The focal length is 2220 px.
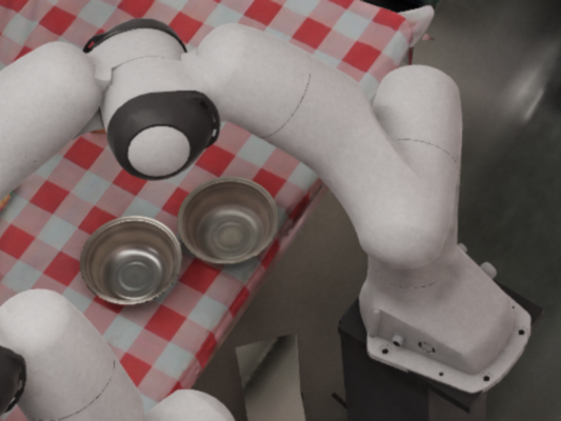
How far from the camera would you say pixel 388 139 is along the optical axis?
2486mm

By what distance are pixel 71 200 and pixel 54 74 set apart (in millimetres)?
618

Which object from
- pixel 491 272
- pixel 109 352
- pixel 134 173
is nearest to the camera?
pixel 109 352

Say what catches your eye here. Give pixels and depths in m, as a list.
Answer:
- steel bowl [224, 227]: 2.943 m

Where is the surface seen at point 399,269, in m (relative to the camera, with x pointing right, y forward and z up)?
(0.143, 2.675, -0.072)

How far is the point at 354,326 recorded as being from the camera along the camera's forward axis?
9.313 ft

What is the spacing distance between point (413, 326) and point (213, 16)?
0.619 meters

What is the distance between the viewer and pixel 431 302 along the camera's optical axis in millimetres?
2730

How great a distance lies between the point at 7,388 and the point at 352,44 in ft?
3.637

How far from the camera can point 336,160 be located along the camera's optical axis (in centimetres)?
247.7

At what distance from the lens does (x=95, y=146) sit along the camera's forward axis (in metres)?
3.026

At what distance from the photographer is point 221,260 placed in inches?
112.93

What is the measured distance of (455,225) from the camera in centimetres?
265.7

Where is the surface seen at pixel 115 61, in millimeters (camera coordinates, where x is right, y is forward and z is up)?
(-181, 2432, 163)

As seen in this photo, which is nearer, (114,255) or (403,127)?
(403,127)

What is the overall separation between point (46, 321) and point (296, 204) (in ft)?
2.724

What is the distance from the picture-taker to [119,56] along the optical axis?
2.435 m

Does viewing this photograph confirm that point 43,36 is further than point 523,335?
Yes
